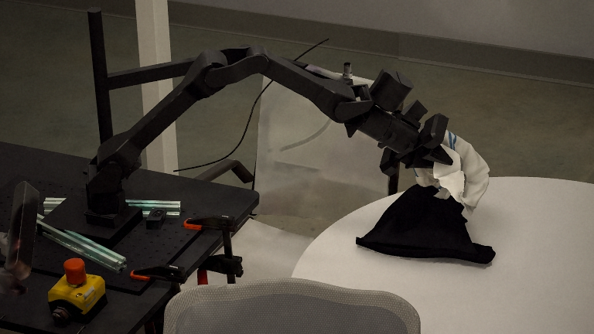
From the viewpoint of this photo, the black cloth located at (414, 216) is 3.6 meters away.
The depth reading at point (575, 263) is 3.5 meters.
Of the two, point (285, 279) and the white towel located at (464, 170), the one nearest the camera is point (285, 279).
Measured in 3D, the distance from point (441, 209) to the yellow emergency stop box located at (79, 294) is 0.8 meters.
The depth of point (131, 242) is 3.4 meters.
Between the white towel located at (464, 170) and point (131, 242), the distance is 0.7 meters.
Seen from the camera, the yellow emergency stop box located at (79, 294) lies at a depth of 3.2 meters.
